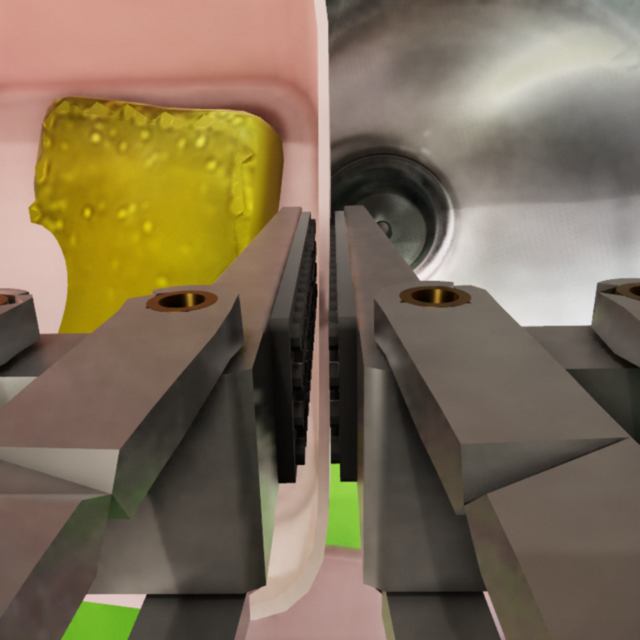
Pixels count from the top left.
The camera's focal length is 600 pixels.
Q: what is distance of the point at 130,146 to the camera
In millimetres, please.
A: 167 millimetres
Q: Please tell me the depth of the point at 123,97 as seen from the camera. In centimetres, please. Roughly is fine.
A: 18 centimetres
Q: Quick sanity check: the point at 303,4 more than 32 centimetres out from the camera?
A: no
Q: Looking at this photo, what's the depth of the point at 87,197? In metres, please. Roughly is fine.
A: 0.17 metres
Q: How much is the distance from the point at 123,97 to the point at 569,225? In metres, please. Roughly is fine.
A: 0.28 metres
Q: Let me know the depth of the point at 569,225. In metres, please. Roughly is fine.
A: 0.36 metres
